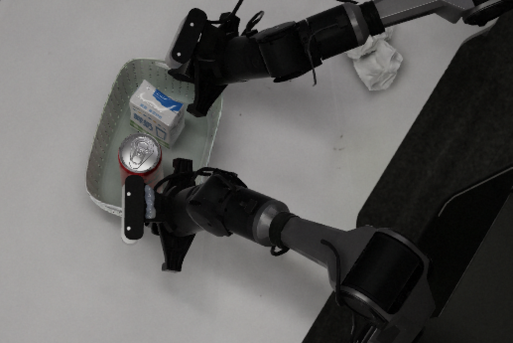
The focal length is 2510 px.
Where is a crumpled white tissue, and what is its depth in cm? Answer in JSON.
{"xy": [376, 67], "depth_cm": 342.4}
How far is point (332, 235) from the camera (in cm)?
291.5
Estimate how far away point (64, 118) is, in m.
3.404
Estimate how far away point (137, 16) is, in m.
3.446
